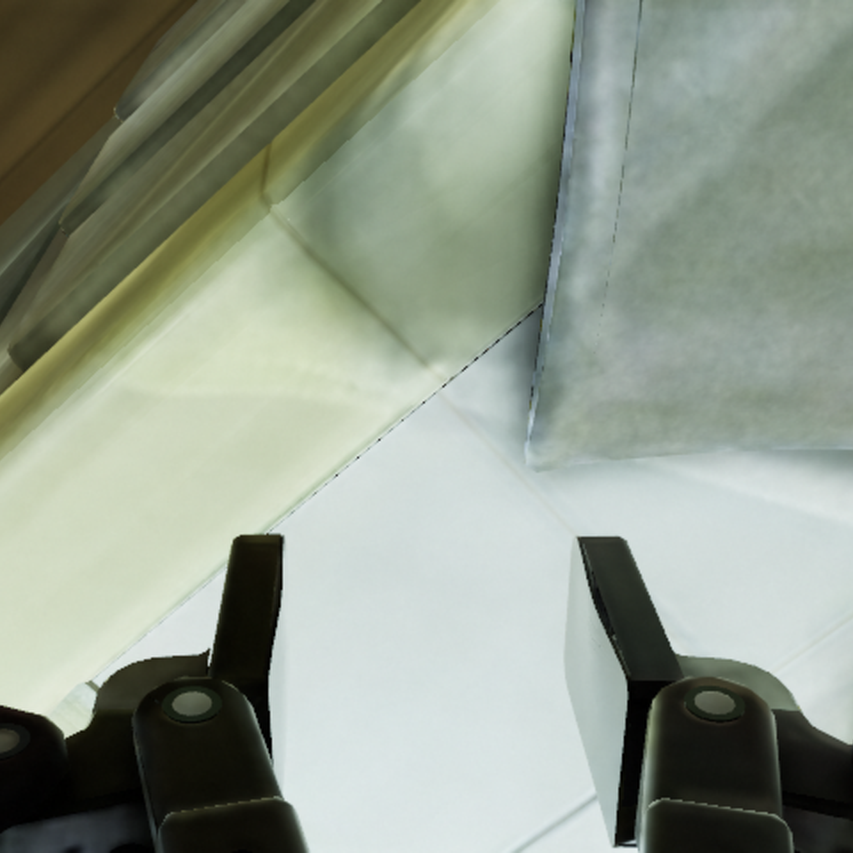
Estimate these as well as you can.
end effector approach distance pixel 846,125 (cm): 10.3
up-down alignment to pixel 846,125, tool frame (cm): 4.3 up
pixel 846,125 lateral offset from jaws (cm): 8.4 right
